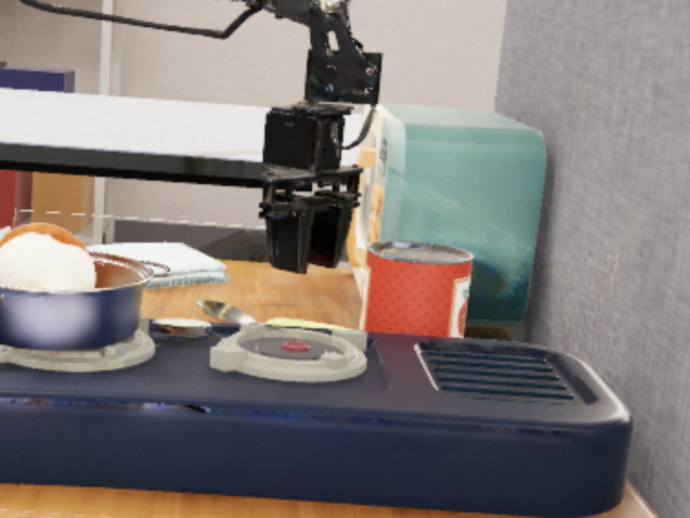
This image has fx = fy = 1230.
est. distance the dark blue toy stove at column 307, row 383 to the pot at column 46, row 329 = 13.0 centimetres
further back: the dark blue toy stove at column 307, row 383 or point column 512, row 263 = Point column 512, row 263
depth reading for the pot at column 46, row 329 = 57.4 centimetres
